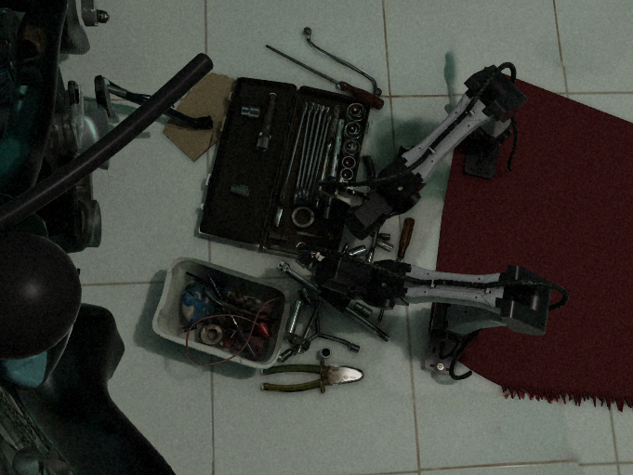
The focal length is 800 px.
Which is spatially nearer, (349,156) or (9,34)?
(9,34)

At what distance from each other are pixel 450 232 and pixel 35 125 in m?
0.944

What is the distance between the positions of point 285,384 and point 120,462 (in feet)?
2.096

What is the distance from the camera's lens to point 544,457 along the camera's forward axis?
1707 mm

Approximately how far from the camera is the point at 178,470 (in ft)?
5.460

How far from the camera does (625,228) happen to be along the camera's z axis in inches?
72.53

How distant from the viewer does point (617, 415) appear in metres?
1.738

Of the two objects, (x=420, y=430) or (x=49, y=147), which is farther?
(x=420, y=430)

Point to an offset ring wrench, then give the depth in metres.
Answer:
[361,71], 1.913 metres

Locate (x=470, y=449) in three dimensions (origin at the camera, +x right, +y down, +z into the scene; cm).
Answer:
(32.9, 45.2, 170.4)

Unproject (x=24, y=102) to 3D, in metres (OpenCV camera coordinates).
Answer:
(-0.462, -0.213, 1.277)

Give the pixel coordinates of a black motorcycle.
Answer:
[11, 209]

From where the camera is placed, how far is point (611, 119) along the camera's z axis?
1.912 metres

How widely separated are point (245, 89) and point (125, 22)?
0.341m

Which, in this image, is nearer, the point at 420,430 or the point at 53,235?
the point at 53,235

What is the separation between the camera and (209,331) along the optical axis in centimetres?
170.7

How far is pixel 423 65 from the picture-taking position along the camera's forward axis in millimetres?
1934

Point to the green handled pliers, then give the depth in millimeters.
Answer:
(336, 372), 1720 millimeters

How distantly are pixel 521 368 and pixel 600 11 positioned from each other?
920 mm

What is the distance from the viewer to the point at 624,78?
6.401 feet
